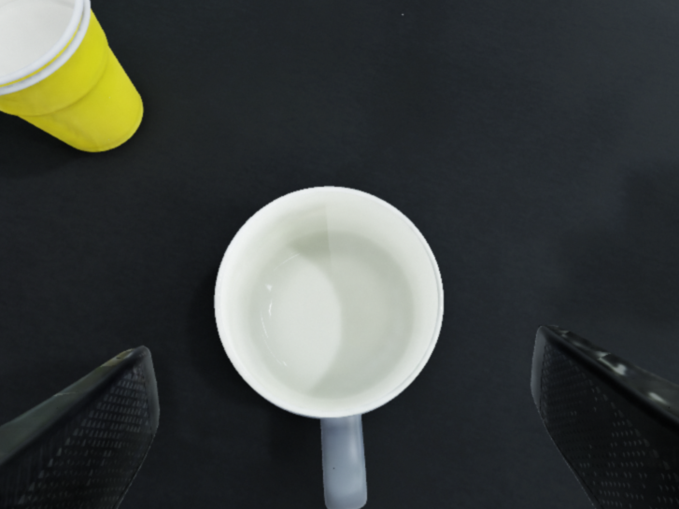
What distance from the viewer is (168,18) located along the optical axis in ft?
0.910

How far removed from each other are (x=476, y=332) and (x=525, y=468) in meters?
0.068

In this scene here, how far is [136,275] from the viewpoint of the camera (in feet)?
0.805

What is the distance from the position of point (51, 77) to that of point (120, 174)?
77 mm

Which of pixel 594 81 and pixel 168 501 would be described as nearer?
pixel 168 501

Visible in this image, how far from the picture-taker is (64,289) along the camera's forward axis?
24.4 centimetres

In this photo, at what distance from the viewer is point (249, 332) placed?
0.223 meters

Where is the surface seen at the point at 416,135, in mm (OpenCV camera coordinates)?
(47, -73, 260)

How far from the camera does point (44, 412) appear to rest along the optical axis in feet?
0.288

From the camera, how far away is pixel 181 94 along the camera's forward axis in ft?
0.875

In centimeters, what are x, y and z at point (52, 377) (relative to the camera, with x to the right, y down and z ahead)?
(-14.3, 6.1, 23.6)

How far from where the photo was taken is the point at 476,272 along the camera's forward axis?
0.243m

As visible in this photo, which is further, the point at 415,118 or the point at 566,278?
the point at 415,118

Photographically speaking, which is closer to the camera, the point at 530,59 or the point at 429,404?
the point at 429,404

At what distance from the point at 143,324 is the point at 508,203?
0.699 feet

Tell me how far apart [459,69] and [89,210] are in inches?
9.33

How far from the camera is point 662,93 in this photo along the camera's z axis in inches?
10.41

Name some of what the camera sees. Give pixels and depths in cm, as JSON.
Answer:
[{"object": "yellow cup", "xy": [95, 93], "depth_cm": 21.4}, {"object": "blue gray cup", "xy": [325, 275], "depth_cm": 23.9}]
